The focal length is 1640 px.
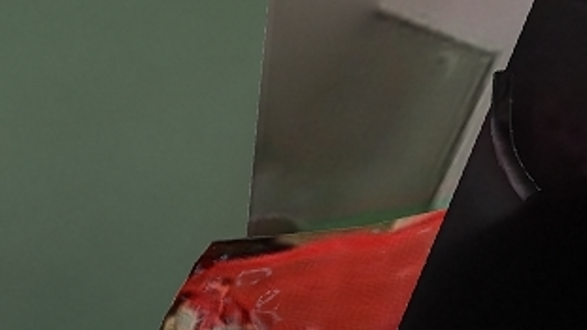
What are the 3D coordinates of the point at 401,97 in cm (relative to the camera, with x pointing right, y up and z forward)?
(10.5, 6.6, 159.4)

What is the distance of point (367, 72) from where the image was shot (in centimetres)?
160.6

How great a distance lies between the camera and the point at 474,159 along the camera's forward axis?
1120 millimetres

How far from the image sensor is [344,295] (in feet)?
4.875

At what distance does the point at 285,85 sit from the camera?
160.8 cm

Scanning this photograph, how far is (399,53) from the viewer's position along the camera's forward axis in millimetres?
1610

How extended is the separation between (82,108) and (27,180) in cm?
11.1

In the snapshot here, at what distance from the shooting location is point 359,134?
158.3 cm

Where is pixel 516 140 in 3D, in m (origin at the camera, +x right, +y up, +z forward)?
(0.153, 0.017, 1.122)

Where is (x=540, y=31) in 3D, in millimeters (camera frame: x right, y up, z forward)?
(174, 94, 1150)

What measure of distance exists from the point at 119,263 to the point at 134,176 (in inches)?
4.33

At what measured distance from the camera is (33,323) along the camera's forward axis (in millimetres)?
1926

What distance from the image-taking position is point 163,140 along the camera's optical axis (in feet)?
6.540

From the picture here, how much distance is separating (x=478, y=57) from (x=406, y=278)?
0.822 ft

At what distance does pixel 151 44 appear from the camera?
6.695ft
